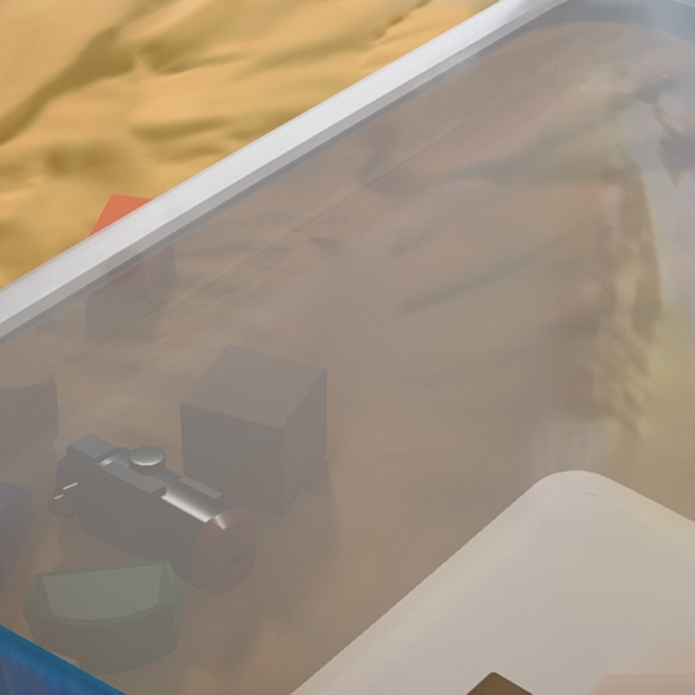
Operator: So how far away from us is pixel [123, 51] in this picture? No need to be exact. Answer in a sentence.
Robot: I'd say 75 centimetres.
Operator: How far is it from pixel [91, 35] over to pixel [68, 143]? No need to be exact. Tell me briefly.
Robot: Just about 8 centimetres.
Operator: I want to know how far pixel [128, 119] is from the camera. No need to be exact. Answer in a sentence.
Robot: The depth is 71 centimetres.
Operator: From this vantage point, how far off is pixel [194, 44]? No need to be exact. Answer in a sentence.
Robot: It's 76 centimetres away.
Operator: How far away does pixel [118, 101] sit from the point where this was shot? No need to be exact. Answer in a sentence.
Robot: That's 72 centimetres.
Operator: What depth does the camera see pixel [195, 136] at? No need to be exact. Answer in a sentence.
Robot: Its depth is about 71 centimetres.
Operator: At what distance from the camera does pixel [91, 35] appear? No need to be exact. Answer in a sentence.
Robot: It's 76 centimetres away.
